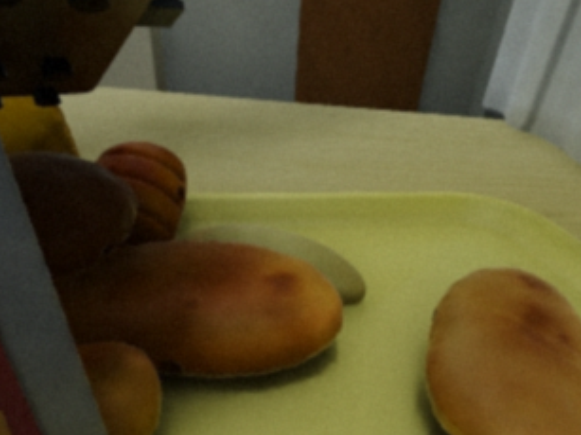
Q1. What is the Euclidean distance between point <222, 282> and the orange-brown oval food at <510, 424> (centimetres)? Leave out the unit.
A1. 6.5

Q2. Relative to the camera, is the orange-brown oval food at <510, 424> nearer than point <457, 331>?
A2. Yes.

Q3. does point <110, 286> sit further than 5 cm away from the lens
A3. Yes.

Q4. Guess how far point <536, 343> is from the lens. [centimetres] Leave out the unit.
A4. 8.3

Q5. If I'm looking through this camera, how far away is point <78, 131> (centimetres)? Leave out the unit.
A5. 26.9

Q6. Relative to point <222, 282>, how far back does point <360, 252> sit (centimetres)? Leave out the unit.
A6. 6.0

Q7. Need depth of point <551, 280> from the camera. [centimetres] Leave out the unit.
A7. 14.5

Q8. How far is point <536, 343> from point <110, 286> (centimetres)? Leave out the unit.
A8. 9.2

